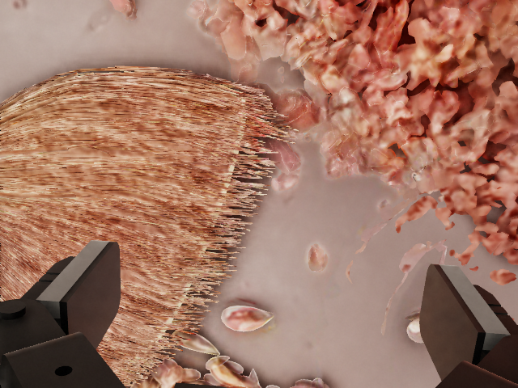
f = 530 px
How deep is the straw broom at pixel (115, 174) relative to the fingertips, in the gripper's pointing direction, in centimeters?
Around 20.3 cm to go.
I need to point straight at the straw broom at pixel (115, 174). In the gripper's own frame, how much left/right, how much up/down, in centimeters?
Move the gripper 11.0 cm left and 2.4 cm down.
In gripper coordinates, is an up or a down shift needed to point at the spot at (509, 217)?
In the tool frame, pointing straight at the spot at (509, 217) requires the gripper to move down.
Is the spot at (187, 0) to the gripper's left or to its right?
Confirmed: left.
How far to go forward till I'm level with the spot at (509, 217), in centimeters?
20.2 cm in the pointing direction.
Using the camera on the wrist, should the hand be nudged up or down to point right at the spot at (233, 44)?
Up, in the camera frame.
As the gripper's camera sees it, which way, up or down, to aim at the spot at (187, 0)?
Up, in the camera frame.
